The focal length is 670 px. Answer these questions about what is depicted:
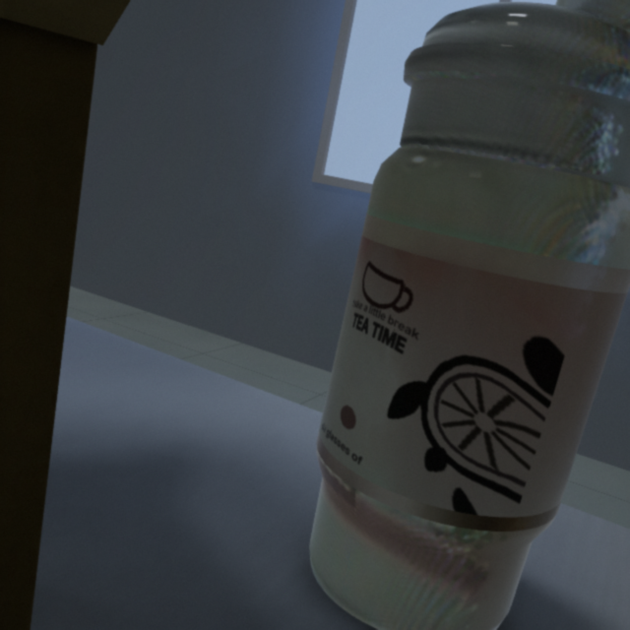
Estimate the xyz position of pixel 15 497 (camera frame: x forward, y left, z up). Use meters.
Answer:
(0.088, 0.040, -0.024)

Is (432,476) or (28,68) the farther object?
(432,476)

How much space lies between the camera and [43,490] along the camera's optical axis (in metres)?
0.091

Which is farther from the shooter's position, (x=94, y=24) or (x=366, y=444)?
(x=366, y=444)

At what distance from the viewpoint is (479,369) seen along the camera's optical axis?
15.5 centimetres

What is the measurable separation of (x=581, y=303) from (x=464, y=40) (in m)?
0.067

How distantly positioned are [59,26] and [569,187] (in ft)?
0.371

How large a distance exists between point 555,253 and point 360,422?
0.064 m

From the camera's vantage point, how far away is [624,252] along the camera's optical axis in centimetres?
15.7

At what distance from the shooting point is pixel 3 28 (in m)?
0.073

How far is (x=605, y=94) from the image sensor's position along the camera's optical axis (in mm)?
146

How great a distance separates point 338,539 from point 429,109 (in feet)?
0.384

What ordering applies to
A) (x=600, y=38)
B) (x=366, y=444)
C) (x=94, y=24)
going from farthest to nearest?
(x=366, y=444), (x=600, y=38), (x=94, y=24)

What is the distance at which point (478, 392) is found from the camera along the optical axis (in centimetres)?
15.7

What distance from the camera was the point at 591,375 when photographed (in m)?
0.166

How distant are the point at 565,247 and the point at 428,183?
0.112 feet

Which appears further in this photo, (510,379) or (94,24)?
(510,379)

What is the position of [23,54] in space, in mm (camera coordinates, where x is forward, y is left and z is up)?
(75, 33, 29)

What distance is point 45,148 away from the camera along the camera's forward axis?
7.9 cm

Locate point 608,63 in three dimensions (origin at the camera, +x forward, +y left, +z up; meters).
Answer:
(0.145, -0.064, 0.054)

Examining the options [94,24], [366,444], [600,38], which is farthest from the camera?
[366,444]

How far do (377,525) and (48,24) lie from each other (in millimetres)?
141

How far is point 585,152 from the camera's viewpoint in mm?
150
